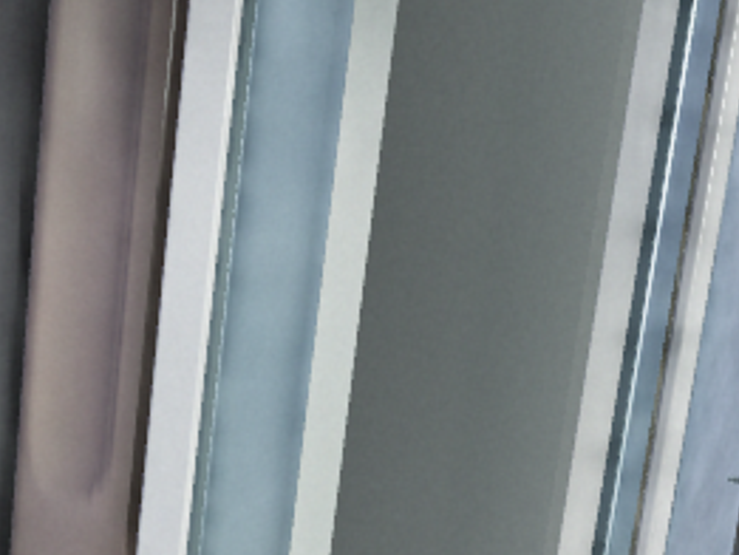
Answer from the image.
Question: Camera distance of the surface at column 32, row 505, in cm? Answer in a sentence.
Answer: In camera coordinates, the surface at column 32, row 505 has a depth of 15.7 cm.

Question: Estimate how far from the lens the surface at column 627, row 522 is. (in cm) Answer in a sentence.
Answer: Along the camera's viewing axis, the surface at column 627, row 522 is 27.0 cm out.

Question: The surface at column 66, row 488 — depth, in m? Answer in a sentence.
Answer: From the viewpoint of this photo, the surface at column 66, row 488 is 0.155 m away.

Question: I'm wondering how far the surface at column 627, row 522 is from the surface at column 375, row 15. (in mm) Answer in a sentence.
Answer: The distance separating the surface at column 375, row 15 and the surface at column 627, row 522 is roughly 150 mm.

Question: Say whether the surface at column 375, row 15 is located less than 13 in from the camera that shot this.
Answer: Yes

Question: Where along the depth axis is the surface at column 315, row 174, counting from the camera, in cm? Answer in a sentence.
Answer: The surface at column 315, row 174 has a depth from the camera of 15.2 cm.

